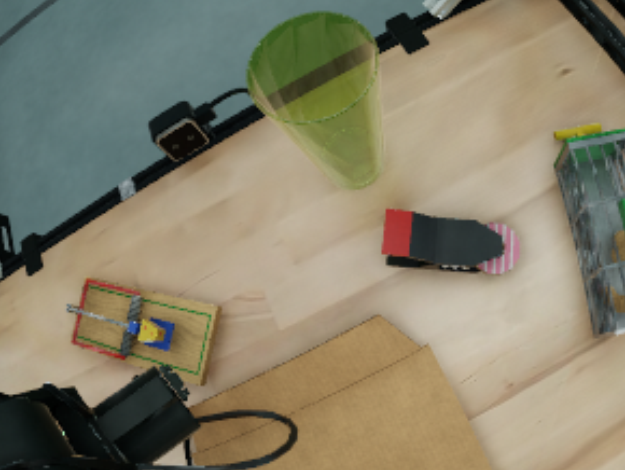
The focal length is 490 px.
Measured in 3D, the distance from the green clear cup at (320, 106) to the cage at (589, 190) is 24.6 centimetres.
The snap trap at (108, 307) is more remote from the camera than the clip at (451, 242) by 7.6 centimetres.
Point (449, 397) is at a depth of 36.9 centimetres.
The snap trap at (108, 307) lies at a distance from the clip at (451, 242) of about 32.9 centimetres.
